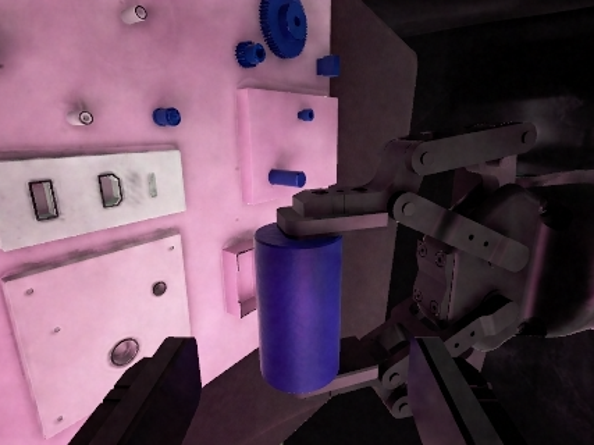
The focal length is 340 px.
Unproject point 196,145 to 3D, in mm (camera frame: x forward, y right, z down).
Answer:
(287, -81, -63)

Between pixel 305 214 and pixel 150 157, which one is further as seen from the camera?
pixel 150 157

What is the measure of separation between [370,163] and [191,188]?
1.121ft

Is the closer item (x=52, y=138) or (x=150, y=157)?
(x=52, y=138)

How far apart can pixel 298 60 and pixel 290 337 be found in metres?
0.325

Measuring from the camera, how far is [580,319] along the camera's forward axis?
141 mm

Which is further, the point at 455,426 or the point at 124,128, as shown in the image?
the point at 124,128

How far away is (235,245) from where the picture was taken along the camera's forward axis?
0.336 metres

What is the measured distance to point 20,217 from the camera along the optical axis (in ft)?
0.650

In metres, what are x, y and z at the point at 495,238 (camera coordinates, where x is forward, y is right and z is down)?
(0.135, 0.081, 0.007)

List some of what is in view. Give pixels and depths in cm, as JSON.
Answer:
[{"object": "blue disc", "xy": [280, 36], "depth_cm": 32.6}, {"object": "small blue peg", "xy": [173, 114], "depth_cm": 24.8}, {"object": "large blue cylinder", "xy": [294, 308], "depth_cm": 11.7}]

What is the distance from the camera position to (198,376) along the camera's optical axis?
99 mm

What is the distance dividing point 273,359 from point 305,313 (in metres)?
0.024

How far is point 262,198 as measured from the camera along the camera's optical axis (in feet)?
1.104

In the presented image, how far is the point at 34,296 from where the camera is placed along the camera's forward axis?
0.686 ft

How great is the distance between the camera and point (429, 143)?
4.73 inches

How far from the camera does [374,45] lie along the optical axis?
0.502 m

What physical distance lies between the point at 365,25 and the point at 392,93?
0.136 meters
